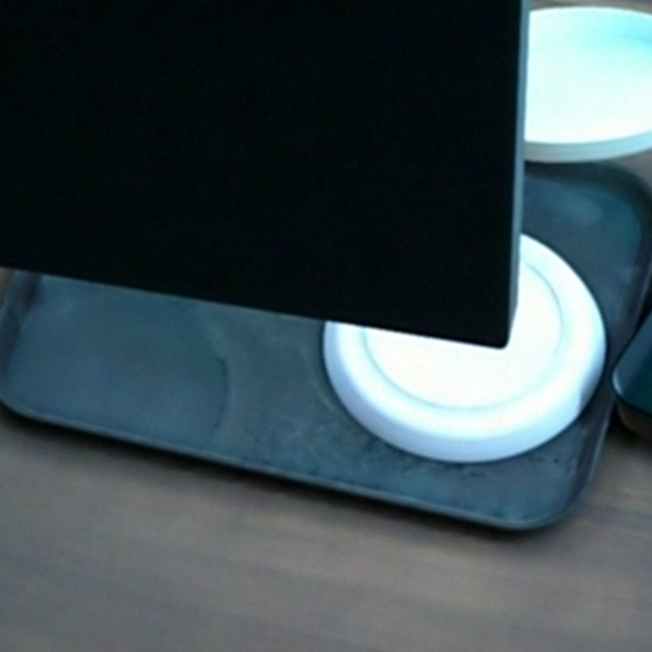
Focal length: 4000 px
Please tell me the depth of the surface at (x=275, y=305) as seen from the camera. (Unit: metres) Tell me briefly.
Somewhere near 1.84 m.
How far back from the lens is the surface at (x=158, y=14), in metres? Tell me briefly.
Estimated at 1.68 m.
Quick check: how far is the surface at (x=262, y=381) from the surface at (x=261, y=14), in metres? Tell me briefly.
Best guess: 0.97 m.
